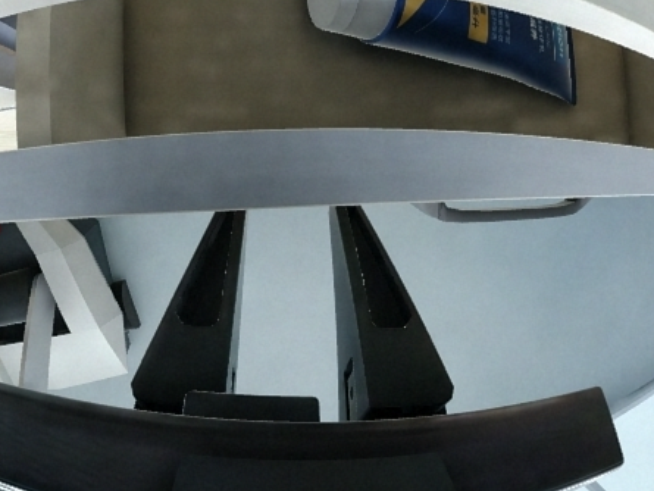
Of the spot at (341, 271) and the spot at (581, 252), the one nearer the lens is the spot at (341, 271).
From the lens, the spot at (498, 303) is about 1.35 meters away.
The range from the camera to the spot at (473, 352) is 1.37 meters.
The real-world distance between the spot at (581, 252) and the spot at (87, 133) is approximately 1.74 meters.
